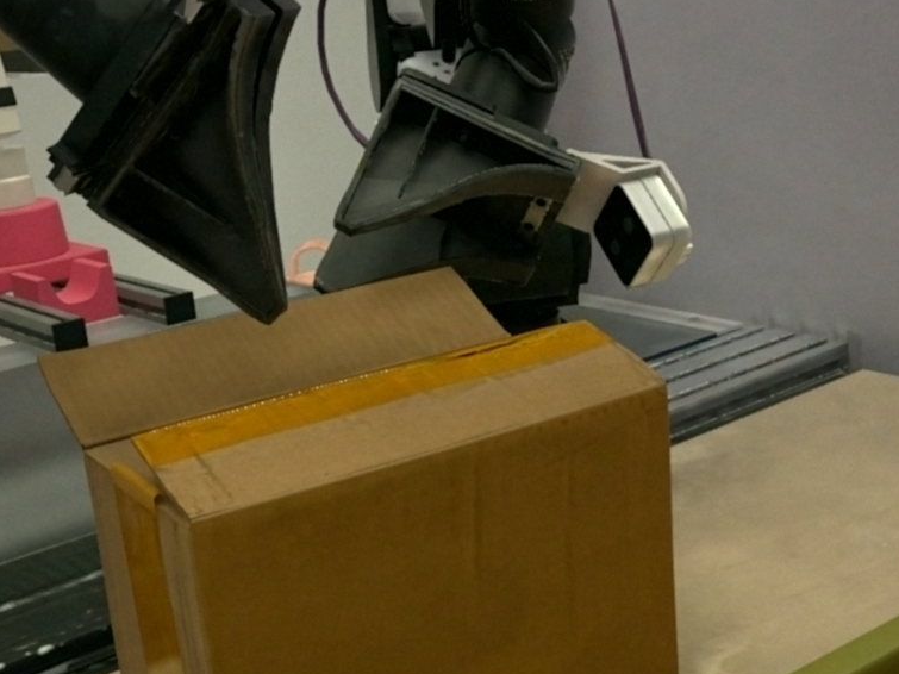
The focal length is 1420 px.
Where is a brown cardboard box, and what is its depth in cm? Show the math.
Position in the image: (453, 578)
Opposite edges: (110, 616), (671, 476)
Apparent size = sqrt((671 - 110)^2 + (616 - 476)^2) = 578 px
Physical size: about 23.1 cm
Depth = focal length * physical size / apparent size = 1420 * 23.1 / 578 = 56.8 cm
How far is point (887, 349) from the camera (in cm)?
104.0
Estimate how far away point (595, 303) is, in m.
1.228
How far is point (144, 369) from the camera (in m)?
0.600
